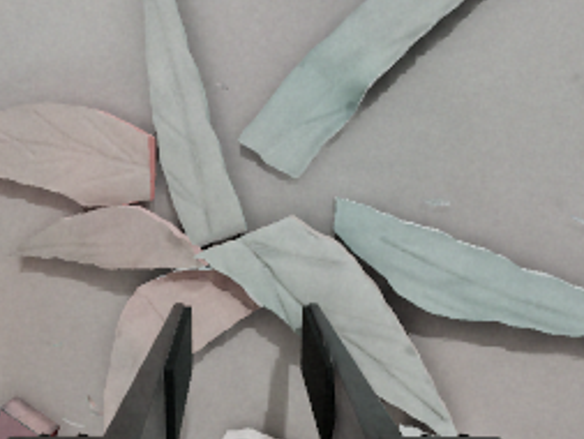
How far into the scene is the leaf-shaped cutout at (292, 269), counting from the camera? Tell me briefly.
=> Roughly 20.0 cm.
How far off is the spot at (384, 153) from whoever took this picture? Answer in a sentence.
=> The camera is 20.4 cm from the spot at (384, 153).
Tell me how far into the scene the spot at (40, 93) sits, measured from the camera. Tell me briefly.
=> Roughly 23.2 cm from the viewpoint.
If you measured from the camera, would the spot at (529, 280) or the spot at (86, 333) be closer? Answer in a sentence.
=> It looks like the spot at (529, 280) is nearer.
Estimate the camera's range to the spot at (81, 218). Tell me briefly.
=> 23.0 cm from the camera.
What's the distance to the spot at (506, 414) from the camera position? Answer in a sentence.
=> That's 21.7 cm.
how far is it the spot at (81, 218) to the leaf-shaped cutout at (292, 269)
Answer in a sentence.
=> It comes to 12.1 cm.
